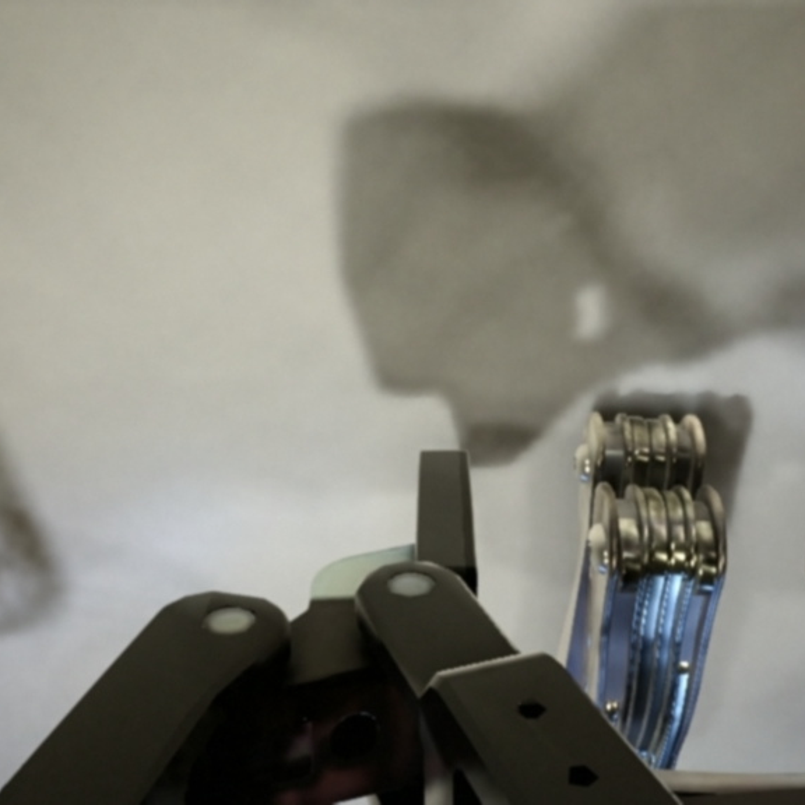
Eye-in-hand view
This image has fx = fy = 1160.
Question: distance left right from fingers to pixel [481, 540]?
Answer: left 2.2 cm

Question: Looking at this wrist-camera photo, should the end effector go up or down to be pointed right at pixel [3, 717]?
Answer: down

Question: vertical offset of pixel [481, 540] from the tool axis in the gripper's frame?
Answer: down 1.8 cm

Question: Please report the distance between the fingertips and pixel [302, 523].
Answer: 5.8 cm

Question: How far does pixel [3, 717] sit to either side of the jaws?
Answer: left 12.1 cm

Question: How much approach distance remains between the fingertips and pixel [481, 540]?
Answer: 2.5 cm

